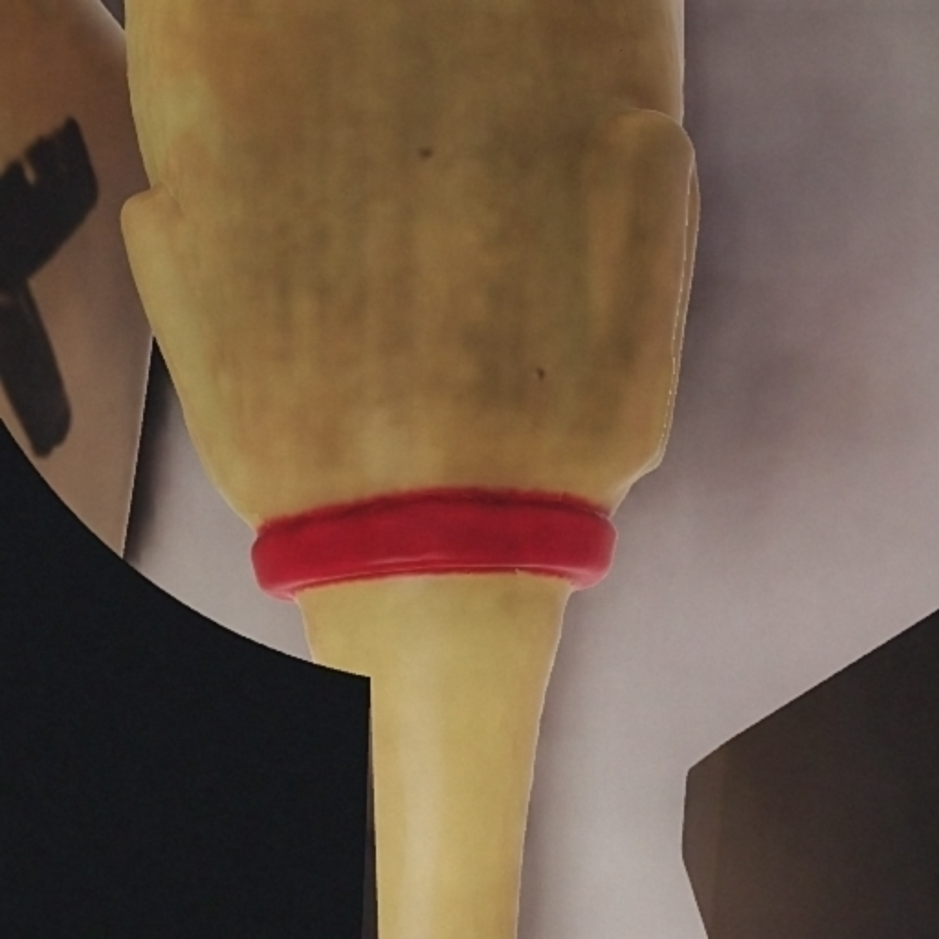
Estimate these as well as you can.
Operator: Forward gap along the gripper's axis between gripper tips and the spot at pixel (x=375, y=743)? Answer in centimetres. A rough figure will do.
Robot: 1 centimetre
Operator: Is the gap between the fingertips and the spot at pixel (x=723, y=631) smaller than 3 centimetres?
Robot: No
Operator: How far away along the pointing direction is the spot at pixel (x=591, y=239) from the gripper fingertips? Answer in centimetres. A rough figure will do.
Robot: 3 centimetres
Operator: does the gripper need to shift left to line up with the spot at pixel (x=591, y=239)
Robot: No
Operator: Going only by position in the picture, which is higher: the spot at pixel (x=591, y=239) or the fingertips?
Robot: The spot at pixel (x=591, y=239)
